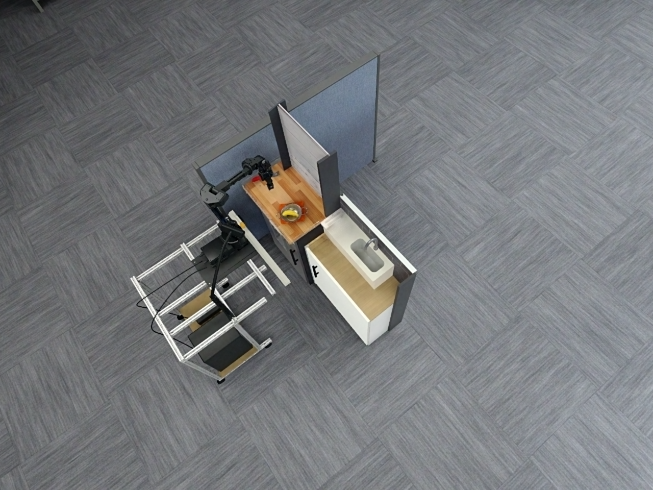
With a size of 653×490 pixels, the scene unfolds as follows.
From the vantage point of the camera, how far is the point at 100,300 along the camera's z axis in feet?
8.24

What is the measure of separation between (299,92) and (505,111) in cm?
143.8

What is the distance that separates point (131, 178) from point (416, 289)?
6.553ft

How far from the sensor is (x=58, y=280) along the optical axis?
8.485 feet

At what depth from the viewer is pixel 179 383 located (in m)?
2.27

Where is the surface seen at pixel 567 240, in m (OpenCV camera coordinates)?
(1.388, -0.025, 2.460)

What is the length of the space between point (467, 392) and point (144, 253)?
6.584 ft

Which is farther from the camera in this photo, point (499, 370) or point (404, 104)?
point (404, 104)

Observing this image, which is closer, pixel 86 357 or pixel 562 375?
pixel 562 375

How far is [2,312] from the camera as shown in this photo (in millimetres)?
2522

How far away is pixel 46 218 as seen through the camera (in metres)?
2.79

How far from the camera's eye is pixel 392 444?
6.800ft

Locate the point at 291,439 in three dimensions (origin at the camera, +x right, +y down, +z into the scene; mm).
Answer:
(-175, 963, 2114)

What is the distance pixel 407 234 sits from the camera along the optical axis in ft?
8.37

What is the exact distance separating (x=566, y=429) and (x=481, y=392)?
0.41 meters

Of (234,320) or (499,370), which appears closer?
(234,320)

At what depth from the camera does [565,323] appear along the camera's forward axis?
2.26 metres
